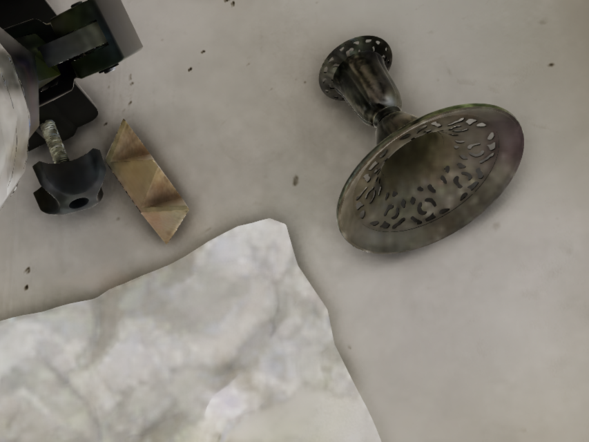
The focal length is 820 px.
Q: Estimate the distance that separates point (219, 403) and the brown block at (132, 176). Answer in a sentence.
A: Point (219, 403) and the brown block at (132, 176) sit about 12.4 centimetres from each other.
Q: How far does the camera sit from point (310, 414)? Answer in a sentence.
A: In this image, the depth of point (310, 414) is roughly 39.6 centimetres.
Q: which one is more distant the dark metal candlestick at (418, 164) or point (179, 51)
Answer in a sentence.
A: Out of the dark metal candlestick at (418, 164) and point (179, 51), the one further from the camera is point (179, 51).
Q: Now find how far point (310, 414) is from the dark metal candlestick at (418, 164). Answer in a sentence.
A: The estimated distance from point (310, 414) to the dark metal candlestick at (418, 164) is 13.3 centimetres.
